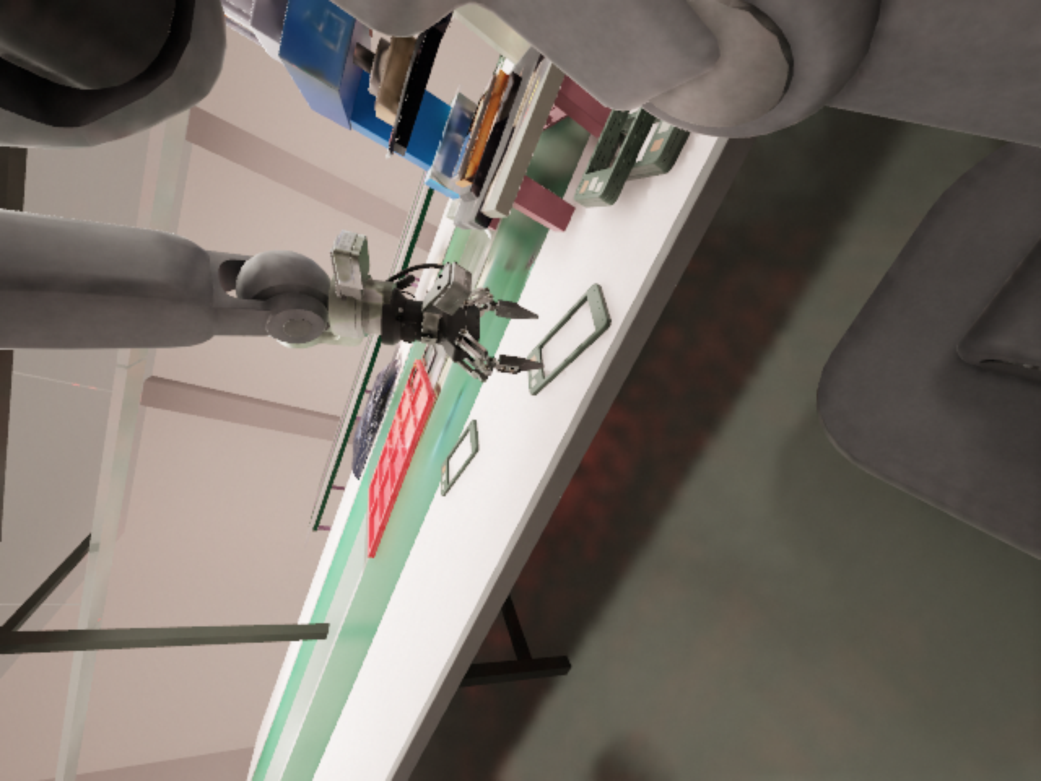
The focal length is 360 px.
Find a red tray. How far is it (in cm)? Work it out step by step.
Position in the image: (409, 423)
Edge pixels: (367, 537), (426, 374)
Apparent span = sqrt((426 - 367)^2 + (537 - 374)^2) = 173 px
Real span ≈ 58.3 cm
Distance = focal length * real span / apparent span = 360 * 58.3 / 173 = 121.3 cm
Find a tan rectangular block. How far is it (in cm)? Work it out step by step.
Position in the image: (391, 64)
Edge pixels: (353, 61), (426, 86)
Apparent span = sqrt((426 - 353)^2 + (86 - 61)^2) = 77 px
Real span ≈ 11.2 cm
Distance = focal length * real span / apparent span = 360 * 11.2 / 77 = 52.4 cm
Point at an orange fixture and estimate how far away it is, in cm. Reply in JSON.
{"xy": [492, 130], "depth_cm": 58.9}
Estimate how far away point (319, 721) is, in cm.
112.9
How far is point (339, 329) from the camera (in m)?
0.393
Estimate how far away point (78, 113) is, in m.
0.177
